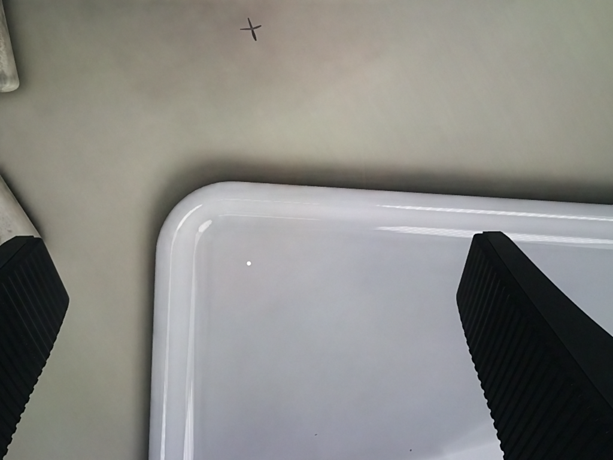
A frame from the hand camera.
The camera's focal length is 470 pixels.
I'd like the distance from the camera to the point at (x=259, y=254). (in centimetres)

about 21.3 centimetres

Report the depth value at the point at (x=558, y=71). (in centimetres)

about 21.3 centimetres

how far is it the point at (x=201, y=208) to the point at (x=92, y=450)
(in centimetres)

about 12.8 centimetres

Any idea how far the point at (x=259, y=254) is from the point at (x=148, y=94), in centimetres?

about 8.7 centimetres

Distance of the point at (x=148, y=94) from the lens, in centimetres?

about 20.9 centimetres

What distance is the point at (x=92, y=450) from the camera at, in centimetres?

about 22.2 centimetres

